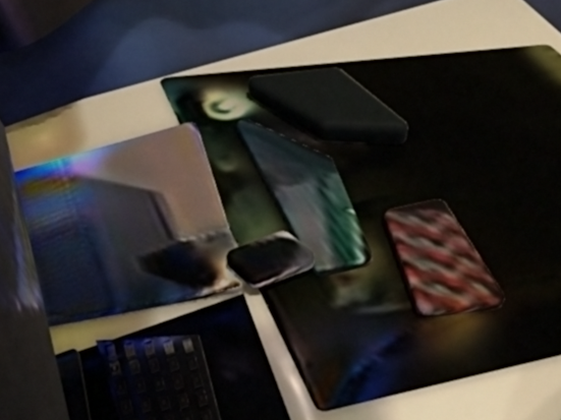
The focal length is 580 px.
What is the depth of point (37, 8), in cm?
48.9
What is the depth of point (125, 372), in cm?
43.0
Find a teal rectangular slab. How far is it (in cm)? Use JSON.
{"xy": [335, 239], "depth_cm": 49.5}
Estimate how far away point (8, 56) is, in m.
0.57
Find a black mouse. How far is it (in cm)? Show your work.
Position in the image: (270, 258)
Edge pixels: (234, 272), (305, 246)
Apparent size = sqrt((305 - 234)**2 + (272 - 246)**2) = 76 px
True size ~ 6.2 cm
Distance from the camera = focal length * true size / apparent size = 580 * 6.2 / 76 = 47.3 cm
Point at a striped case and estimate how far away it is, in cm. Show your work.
Position in the image: (442, 273)
Edge pixels: (403, 273), (474, 248)
Apparent size = sqrt((474 - 403)**2 + (273 - 248)**2) = 75 px
True size ~ 6.4 cm
Distance from the camera = focal length * true size / apparent size = 580 * 6.4 / 75 = 49.5 cm
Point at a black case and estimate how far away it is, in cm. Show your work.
Position in the image: (360, 112)
Edge pixels: (279, 73), (394, 143)
Apparent size = sqrt((394 - 279)**2 + (143 - 73)**2) = 135 px
True size ~ 14.2 cm
Distance from the camera = focal length * true size / apparent size = 580 * 14.2 / 135 = 61.0 cm
